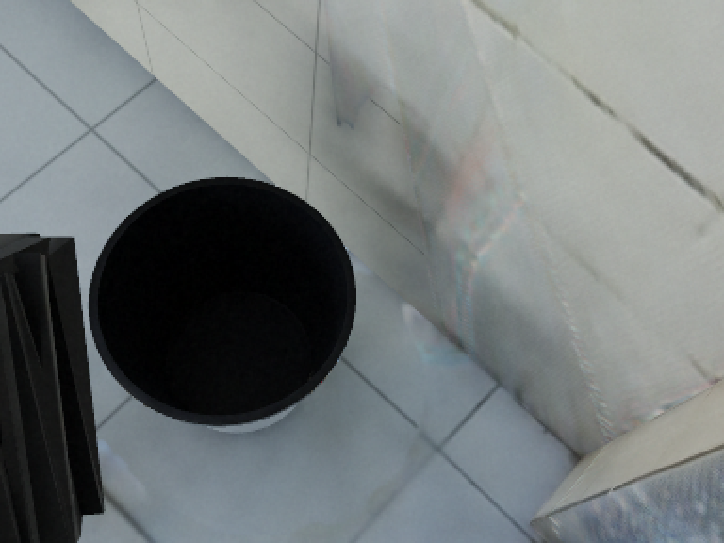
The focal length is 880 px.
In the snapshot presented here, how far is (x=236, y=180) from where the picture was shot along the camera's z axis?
1.111 m

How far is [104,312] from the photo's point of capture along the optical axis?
1.063 meters

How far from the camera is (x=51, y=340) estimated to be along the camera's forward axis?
0.255 feet

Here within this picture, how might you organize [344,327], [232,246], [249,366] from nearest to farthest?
[344,327] → [232,246] → [249,366]

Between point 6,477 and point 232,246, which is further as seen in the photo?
point 232,246

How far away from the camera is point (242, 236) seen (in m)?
1.218

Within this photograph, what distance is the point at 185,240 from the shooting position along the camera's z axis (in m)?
1.192

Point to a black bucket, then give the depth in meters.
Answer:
(178, 321), 1.328 meters

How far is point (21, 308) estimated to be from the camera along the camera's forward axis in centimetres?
7.4

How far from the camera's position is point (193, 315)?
52.83 inches

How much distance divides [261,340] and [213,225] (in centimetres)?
22.6

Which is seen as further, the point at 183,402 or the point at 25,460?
the point at 183,402

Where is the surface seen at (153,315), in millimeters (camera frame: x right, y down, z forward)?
(-288, 61, 1240)

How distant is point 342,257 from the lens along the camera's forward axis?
108.3 centimetres

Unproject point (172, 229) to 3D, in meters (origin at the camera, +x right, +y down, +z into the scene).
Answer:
(-0.244, -0.055, 1.154)

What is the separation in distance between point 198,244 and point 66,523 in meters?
1.152

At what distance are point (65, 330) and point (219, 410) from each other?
1240 mm

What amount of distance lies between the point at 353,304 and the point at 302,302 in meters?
0.246
